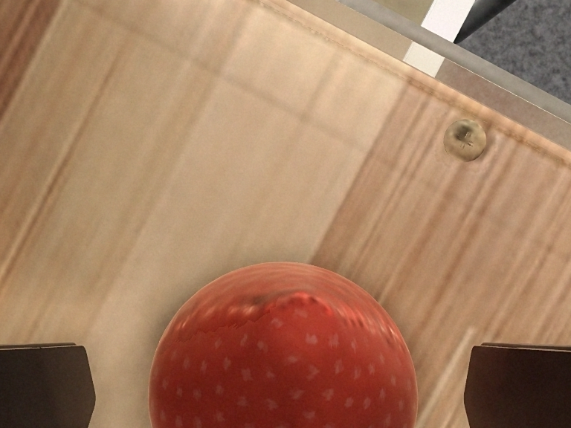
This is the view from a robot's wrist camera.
Distance of point x=140, y=296 from the lens? Roughly is fine.
5 in
Distance of point x=227, y=255 from the lens? Roughly is fine.
5 in
Distance of point x=272, y=371 from the lens? Roughly is fine.
3 in
